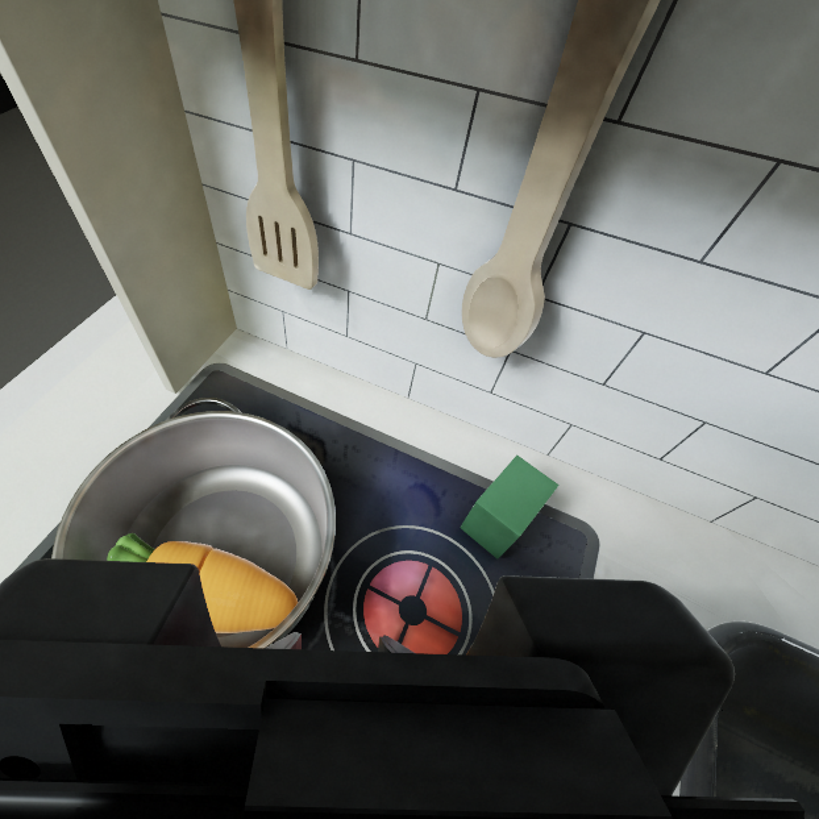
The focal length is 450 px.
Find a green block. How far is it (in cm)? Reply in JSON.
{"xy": [523, 502], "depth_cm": 22.7}
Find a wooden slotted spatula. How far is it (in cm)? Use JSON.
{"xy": [287, 235], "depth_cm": 22.3}
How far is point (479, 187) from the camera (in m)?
0.186
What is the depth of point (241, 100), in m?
0.207
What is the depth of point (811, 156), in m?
0.135
